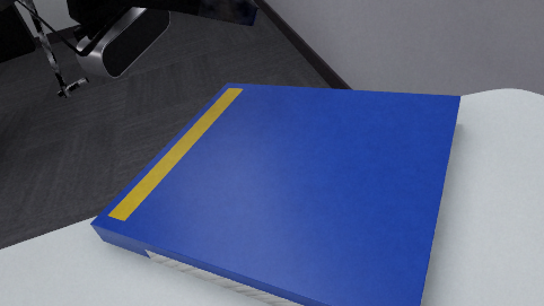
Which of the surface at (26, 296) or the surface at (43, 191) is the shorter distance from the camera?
The surface at (26, 296)
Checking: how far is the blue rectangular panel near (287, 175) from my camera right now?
14.9 centimeters
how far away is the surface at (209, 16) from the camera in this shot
17.8 centimeters
